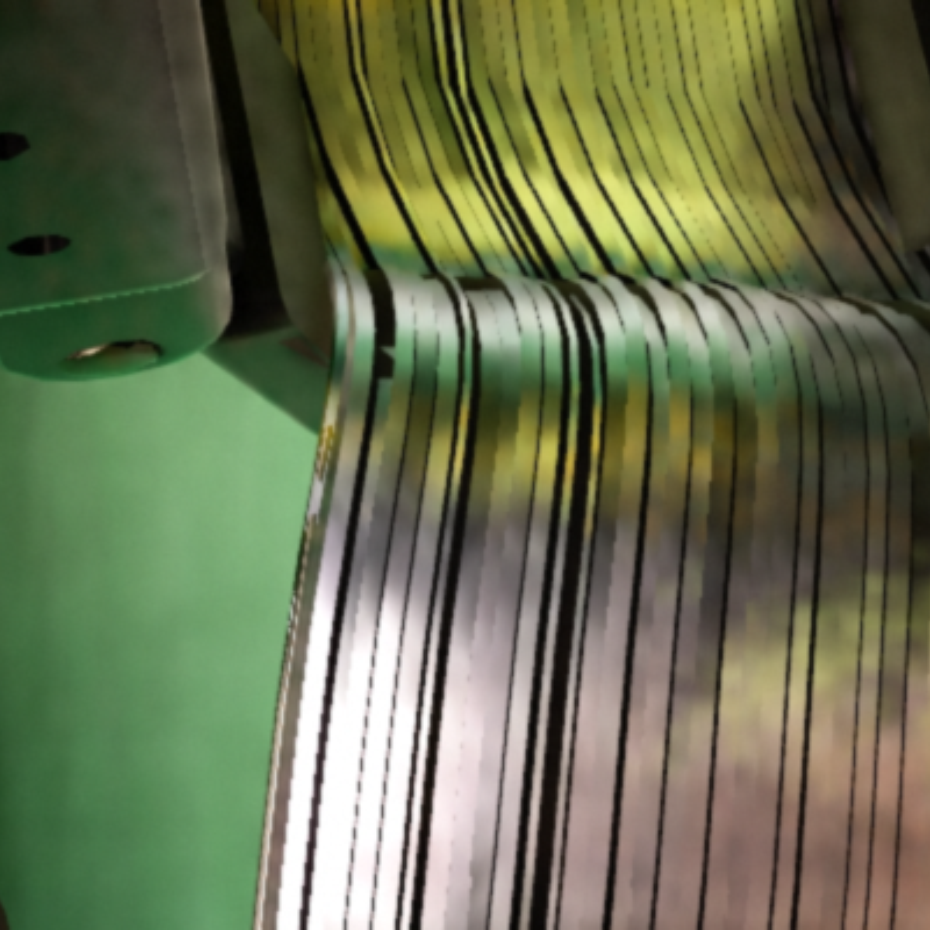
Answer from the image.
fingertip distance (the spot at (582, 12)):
6 centimeters
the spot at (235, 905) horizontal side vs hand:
left
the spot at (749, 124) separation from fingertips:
5 centimeters
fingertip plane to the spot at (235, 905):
10 centimeters
